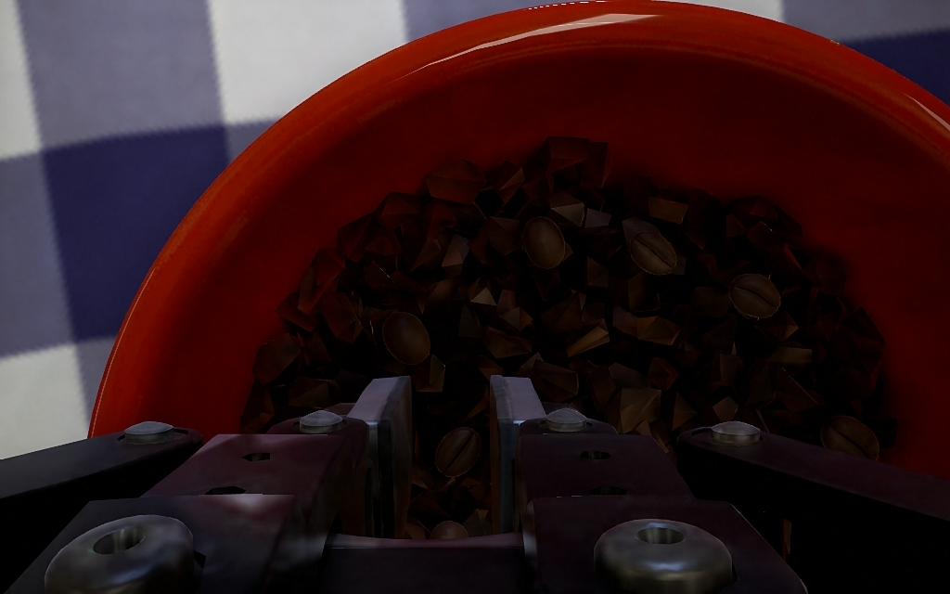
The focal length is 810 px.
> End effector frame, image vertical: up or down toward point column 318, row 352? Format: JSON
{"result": "up"}
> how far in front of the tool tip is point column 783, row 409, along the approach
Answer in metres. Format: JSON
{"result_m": 0.012}
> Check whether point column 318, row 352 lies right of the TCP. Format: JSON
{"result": false}
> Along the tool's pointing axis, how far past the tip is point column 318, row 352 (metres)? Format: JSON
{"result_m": 0.013}
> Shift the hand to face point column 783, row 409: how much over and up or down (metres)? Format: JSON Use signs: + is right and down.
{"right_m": 0.062, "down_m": -0.002}
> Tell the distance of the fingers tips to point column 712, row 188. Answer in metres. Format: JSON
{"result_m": 0.068}
